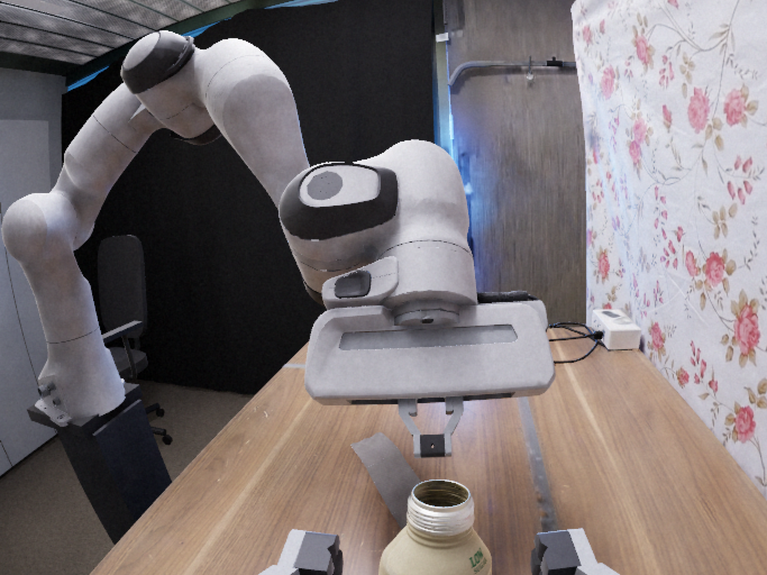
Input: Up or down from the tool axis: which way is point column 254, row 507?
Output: It's down.
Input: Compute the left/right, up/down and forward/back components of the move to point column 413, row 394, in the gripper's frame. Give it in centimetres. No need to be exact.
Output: The gripper should go 2 cm left, 5 cm down and 19 cm forward.
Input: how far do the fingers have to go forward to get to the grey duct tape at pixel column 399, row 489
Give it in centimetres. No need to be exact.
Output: Around 29 cm to go.
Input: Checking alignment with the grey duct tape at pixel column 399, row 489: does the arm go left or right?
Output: The grey duct tape at pixel column 399, row 489? left.
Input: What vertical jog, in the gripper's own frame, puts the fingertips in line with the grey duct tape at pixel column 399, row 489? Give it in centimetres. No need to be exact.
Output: It's 22 cm down in the gripper's frame.
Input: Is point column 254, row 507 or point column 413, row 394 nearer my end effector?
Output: Go with point column 413, row 394.
